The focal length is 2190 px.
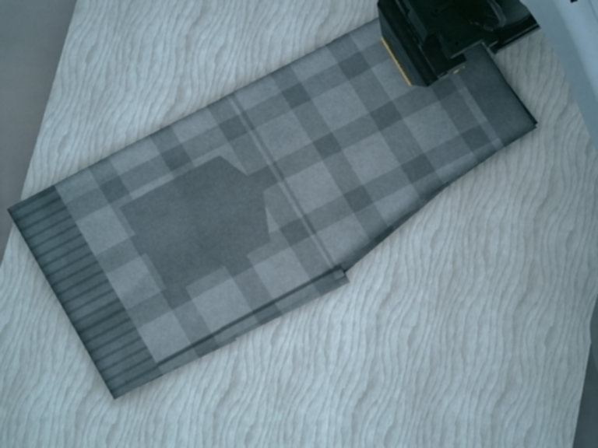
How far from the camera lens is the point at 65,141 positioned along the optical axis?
4.480 feet

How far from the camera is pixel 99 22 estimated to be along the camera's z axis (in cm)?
139.7

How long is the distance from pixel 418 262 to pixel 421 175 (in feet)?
0.179

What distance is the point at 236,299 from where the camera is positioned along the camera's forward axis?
1313mm

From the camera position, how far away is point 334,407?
1.295m

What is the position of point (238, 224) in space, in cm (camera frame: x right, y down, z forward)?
(-3.7, 0.0, 133.2)

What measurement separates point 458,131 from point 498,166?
1.30 inches

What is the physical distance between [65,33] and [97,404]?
0.318 meters

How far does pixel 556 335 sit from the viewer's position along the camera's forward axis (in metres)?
1.309

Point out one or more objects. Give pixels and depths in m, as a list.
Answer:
- short trousers [324,193]: 1.338 m

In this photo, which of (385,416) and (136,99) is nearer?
(385,416)

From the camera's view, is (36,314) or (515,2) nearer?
(515,2)

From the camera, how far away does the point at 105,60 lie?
1.387 m

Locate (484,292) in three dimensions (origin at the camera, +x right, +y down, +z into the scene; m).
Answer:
(0.112, 0.041, 1.320)

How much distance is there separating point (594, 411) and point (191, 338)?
27.3cm

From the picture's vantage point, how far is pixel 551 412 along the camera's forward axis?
1291 millimetres

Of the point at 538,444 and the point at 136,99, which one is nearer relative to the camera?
the point at 538,444

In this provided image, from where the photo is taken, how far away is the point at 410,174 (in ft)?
4.401
